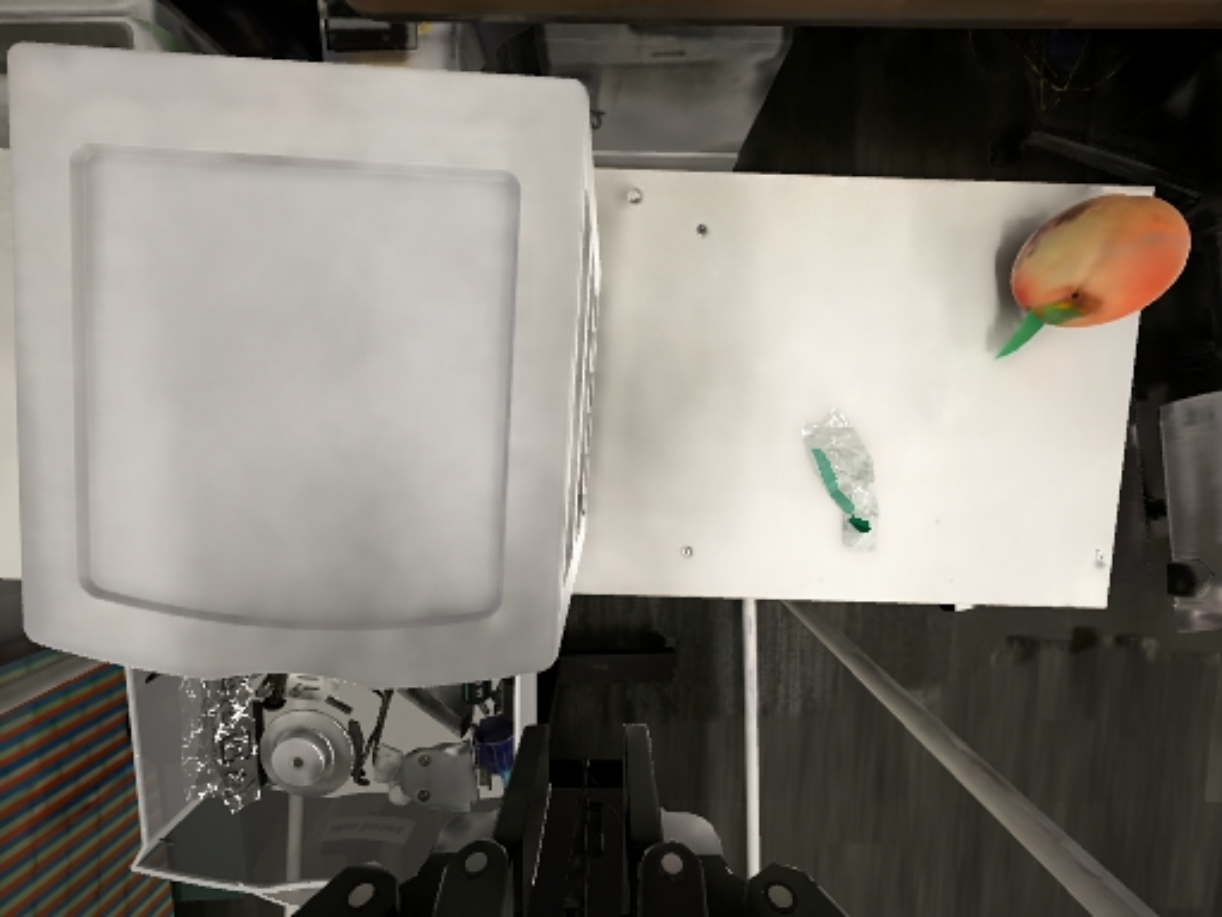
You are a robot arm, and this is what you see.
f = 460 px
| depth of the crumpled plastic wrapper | 0.316 metres |
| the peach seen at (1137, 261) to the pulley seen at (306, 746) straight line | 0.485 metres |
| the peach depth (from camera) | 0.251 metres |
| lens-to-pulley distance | 0.209 metres |
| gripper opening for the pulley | 0.044 metres |
